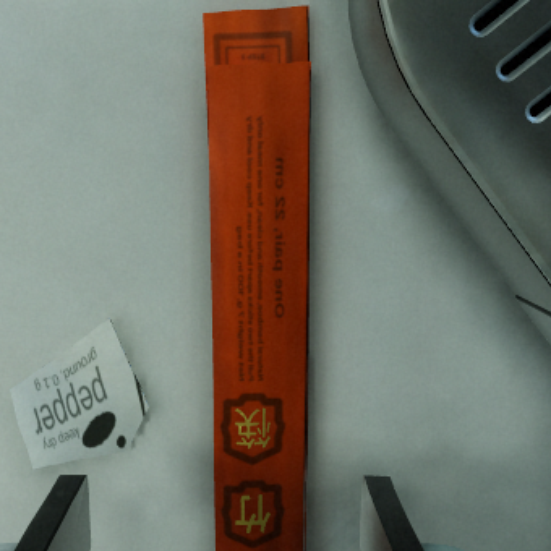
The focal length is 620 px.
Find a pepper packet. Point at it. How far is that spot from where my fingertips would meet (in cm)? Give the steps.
Where the fingertips would meet: pixel (223, 494), depth ≈ 17.1 cm
Pepper packet: pixel (72, 412), depth ≈ 18.7 cm
Ahead = object depth - fingertip depth = 18.7 - 17.1 = 1.6 cm
Right of the fingertips ≈ -4.6 cm
Down from the fingertips ≈ -2.0 cm
Straight-line distance = √(ahead² + right² + down²) = √(1.6² + (-4.6)² + (-2.0)²) = 5.3 cm
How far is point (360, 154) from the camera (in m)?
0.17
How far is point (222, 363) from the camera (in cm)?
17.6
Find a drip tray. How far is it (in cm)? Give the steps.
Position in the image: (456, 188)
Edge pixels: (348, 6), (533, 302)
Apparent size = √((533 - 348)² + (302 - 6)²) = 349 px
Real size ≈ 9.0 cm
Distance from the camera = focal length · real size / apparent size = 620 · 9.0 / 349 = 16.0 cm
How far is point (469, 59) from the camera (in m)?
0.13
